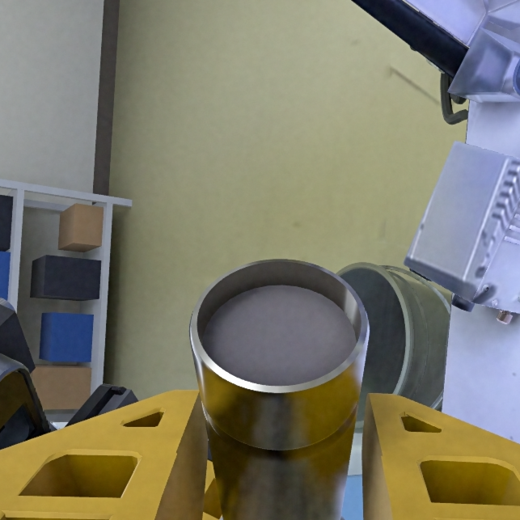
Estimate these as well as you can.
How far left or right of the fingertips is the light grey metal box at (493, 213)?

right: 93 mm

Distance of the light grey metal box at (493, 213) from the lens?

295 mm

